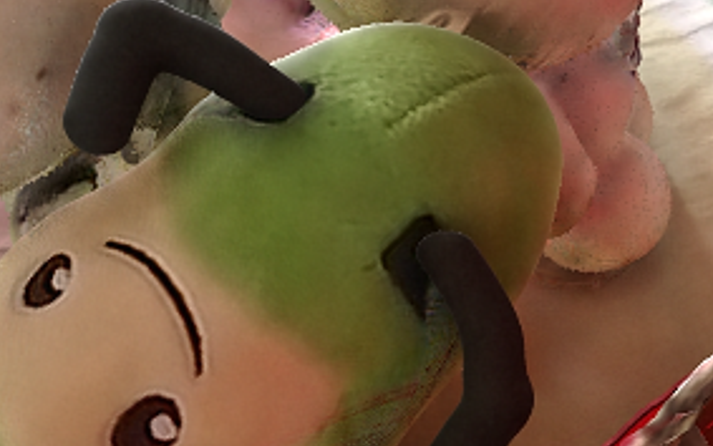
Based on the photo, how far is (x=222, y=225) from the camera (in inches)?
8.97

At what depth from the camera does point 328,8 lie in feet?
0.893

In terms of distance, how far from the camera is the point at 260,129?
0.230 metres

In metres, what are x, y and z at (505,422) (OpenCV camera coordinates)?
(0.023, 0.030, 0.218)

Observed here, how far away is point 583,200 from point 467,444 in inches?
2.79

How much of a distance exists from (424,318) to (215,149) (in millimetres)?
43

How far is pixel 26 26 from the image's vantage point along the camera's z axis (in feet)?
0.786

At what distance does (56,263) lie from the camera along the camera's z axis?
240 mm

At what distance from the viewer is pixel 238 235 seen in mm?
226

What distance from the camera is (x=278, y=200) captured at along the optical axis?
22.4 centimetres

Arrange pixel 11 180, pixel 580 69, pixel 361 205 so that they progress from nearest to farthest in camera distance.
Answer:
pixel 361 205 → pixel 11 180 → pixel 580 69

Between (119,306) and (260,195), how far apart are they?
0.029 m

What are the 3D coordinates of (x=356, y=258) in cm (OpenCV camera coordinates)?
(0.0, 0.5, 22.3)

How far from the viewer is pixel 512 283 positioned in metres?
0.242

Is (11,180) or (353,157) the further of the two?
(11,180)

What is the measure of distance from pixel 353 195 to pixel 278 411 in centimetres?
3.6

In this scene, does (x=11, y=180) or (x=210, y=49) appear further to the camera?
(x=11, y=180)
